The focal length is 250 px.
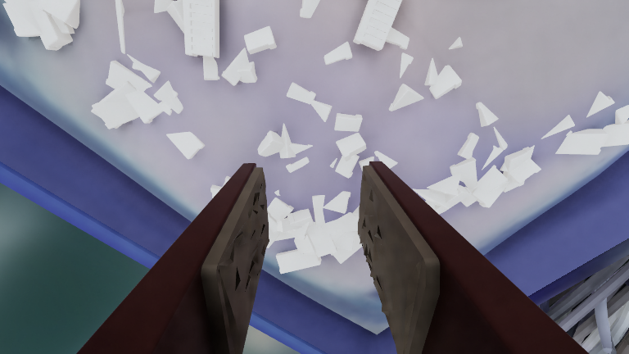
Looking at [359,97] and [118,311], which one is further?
[359,97]

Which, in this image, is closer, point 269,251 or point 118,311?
point 118,311

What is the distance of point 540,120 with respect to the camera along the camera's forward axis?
0.095 metres

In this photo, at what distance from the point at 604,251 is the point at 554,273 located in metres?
0.023

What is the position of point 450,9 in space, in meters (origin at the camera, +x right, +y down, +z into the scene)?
(0.042, -0.052, 0.078)

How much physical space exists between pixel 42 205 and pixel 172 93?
7.9cm

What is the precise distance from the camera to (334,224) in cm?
11.2

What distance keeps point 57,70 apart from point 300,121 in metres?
0.092

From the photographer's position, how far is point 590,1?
7.4 cm

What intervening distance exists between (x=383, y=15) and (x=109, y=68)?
9.6cm

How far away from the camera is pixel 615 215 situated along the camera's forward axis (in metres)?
0.126

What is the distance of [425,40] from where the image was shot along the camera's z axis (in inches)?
3.36

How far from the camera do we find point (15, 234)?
0.504 ft

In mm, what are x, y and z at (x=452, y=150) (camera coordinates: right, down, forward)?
(55, -11, 100)

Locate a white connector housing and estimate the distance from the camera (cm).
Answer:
(380,21), 7.9 cm

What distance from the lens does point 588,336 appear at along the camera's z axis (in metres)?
0.149

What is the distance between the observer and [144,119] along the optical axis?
0.304 feet

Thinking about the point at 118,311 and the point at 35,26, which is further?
the point at 35,26
